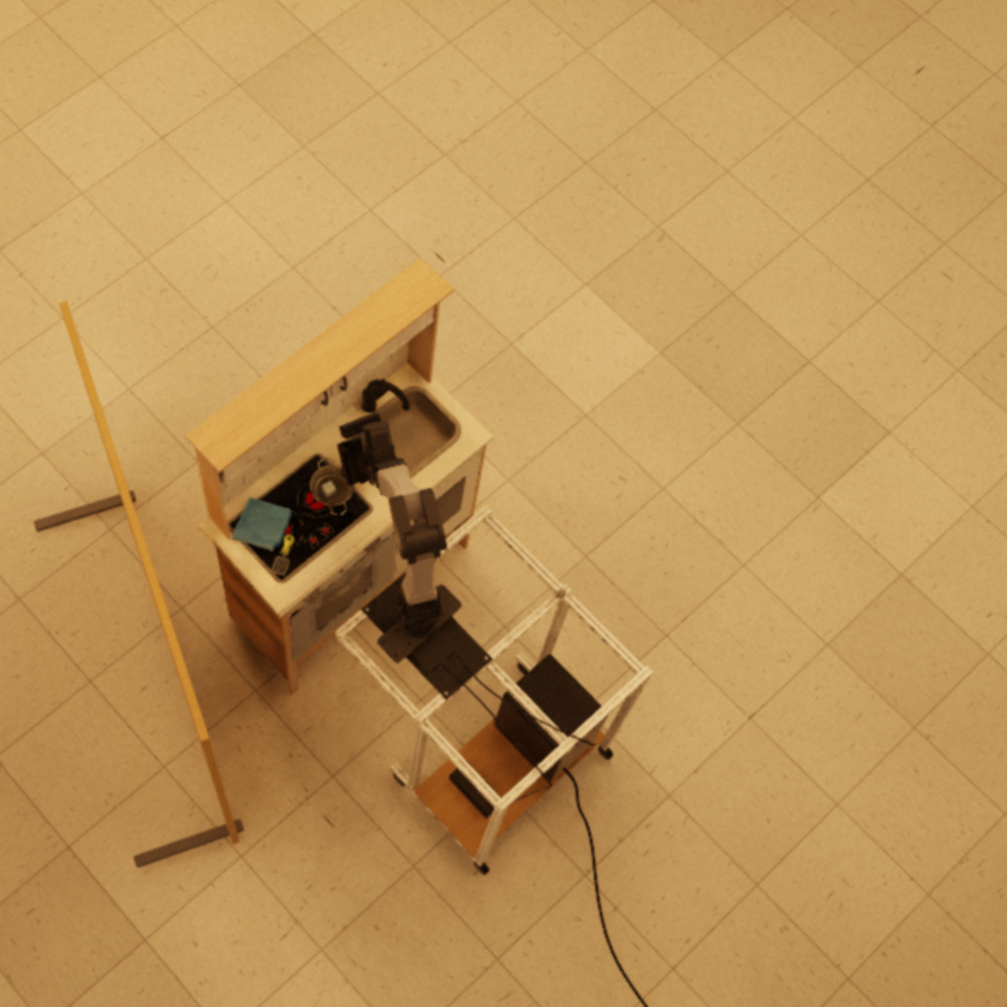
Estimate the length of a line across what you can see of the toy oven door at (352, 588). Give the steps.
Actual span ≈ 32.6 cm
Edge pixels: (291, 640), (394, 554)
Span in the image = √((394 - 291)² + (640 - 554)²) = 134 px
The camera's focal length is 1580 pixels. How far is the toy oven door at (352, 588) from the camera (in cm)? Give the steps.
Depth = focal length × actual span / span in the image = 1580 × 32.6 / 134 = 384.4 cm
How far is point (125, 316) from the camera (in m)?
4.556
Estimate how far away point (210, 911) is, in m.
3.894
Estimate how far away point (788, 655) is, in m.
4.204
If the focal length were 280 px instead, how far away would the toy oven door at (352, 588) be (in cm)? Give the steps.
Depth = focal length × actual span / span in the image = 280 × 32.6 / 134 = 68.1 cm
